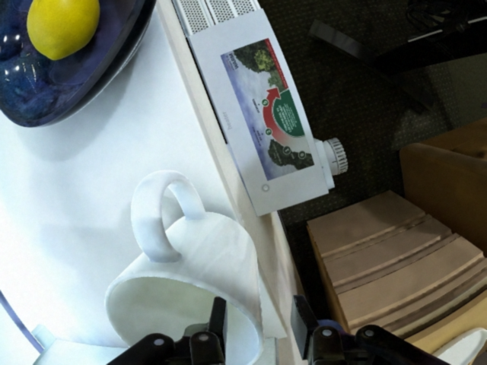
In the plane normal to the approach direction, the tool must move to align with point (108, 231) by 14.6 cm left and 2.5 cm up.
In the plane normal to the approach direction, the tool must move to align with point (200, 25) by 7.5 cm left and 30.8 cm up.
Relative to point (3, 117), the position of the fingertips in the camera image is lower.
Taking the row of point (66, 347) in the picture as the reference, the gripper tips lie above it.
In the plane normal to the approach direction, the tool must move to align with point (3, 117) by 32.0 cm left and 15.9 cm up.
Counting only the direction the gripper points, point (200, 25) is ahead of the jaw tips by 18.0 cm.
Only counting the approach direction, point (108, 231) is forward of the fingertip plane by 8.1 cm.
